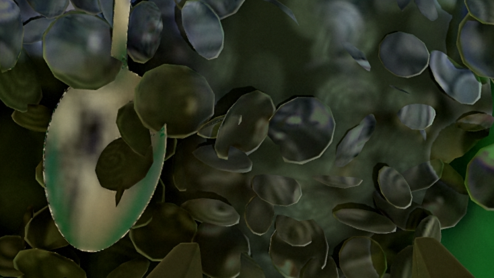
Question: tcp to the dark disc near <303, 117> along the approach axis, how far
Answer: Around 143 mm

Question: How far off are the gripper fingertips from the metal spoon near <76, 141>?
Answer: Around 166 mm

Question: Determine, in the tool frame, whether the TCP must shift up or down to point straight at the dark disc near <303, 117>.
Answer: Down

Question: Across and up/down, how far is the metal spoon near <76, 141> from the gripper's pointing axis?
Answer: Left: 75 mm, then down: 64 mm

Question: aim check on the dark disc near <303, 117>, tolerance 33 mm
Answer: No

